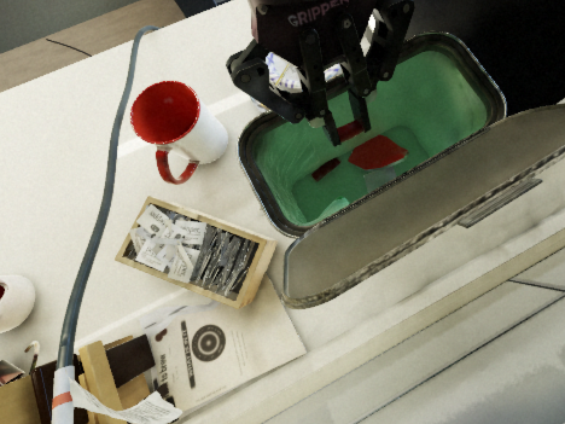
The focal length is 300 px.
### Which of these two is further from the camera: the metal bin seen at 360,240, the printed leaflet seen at 238,341?
printed leaflet

### Which of these two is further from the camera: the surface at 363,274, the surface at 102,384?
surface at 102,384

### Which of these two is further from the camera: the surface at 547,96, the surface at 319,285?
surface at 547,96

### Which of these two is further from the camera: the surface at 1,110, the surface at 383,244?
surface at 1,110

### please estimate depth for the surface at 461,291
Give it in centimeters. Just the number.
31.9

